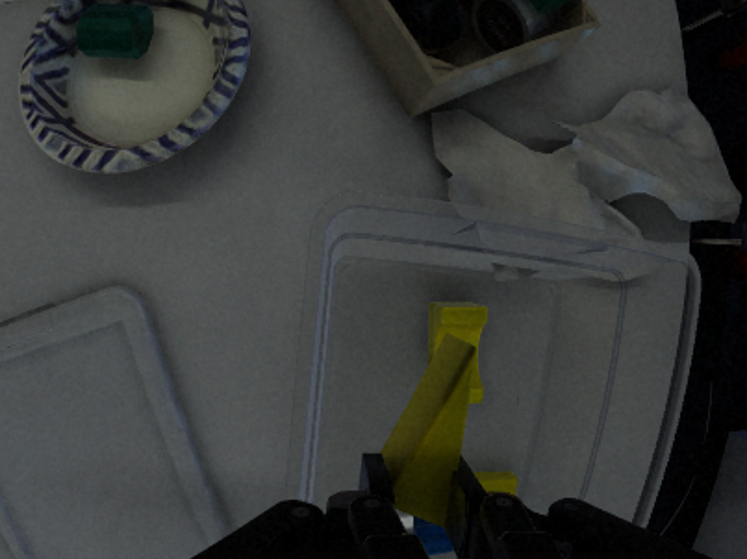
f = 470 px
[INFO] the white plastic lid at <62, 447> left/right from fingers: 221 mm left.
[INFO] range to the patterned bowl at <167, 102> from gripper tips: 262 mm.
[INFO] the crumpled white tissue at <653, 145> offset from gripper (L/R): 205 mm right.
[INFO] tool tip to the white plastic lid at <62, 447> along axis: 126 mm.
